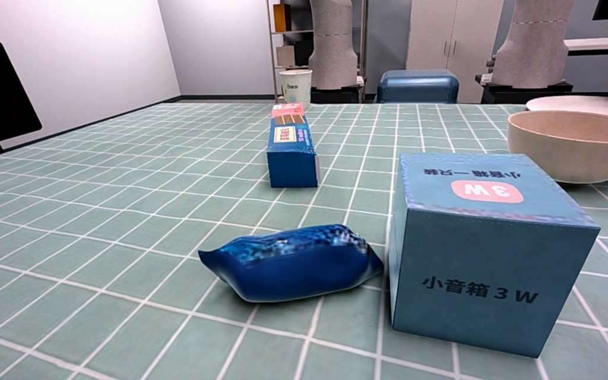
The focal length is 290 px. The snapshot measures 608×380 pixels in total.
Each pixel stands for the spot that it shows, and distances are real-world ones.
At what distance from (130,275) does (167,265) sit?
0.026 m

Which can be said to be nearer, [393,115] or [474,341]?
[474,341]

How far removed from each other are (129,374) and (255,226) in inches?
5.49

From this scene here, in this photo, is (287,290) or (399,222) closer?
(399,222)

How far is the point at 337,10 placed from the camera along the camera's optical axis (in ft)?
2.512

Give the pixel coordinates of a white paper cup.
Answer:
(290, 80)

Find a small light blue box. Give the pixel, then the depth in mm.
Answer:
[468, 229], 126 mm

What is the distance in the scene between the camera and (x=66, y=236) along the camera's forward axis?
0.272 meters

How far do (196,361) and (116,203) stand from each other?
23.7cm

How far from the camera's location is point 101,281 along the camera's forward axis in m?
0.217

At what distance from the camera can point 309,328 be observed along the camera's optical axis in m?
0.171

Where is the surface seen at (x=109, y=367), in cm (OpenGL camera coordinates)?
(-10.6, -9.6, -15.8)

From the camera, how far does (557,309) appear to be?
132 millimetres

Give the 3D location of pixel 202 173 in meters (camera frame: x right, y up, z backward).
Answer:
(-0.133, 0.022, -0.384)

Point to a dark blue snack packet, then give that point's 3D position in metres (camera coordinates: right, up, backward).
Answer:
(269, 259), at (-0.021, -0.041, -0.173)

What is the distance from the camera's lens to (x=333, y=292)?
194 millimetres

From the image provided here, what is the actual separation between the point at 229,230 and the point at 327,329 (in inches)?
5.28

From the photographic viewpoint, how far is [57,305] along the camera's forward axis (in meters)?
0.198

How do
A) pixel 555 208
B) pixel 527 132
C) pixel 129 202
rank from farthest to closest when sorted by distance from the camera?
pixel 129 202, pixel 527 132, pixel 555 208

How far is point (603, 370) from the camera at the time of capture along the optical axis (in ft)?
0.464
